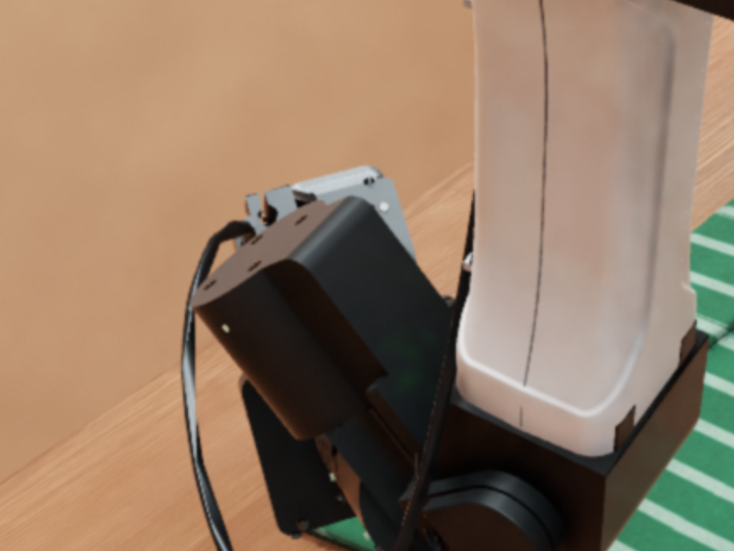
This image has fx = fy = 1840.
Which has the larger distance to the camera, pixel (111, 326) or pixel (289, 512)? Pixel (111, 326)
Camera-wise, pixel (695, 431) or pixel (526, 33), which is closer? Pixel (526, 33)
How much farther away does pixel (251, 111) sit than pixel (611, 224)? 591 millimetres
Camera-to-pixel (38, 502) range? 1013 millimetres
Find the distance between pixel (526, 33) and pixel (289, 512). 315 millimetres
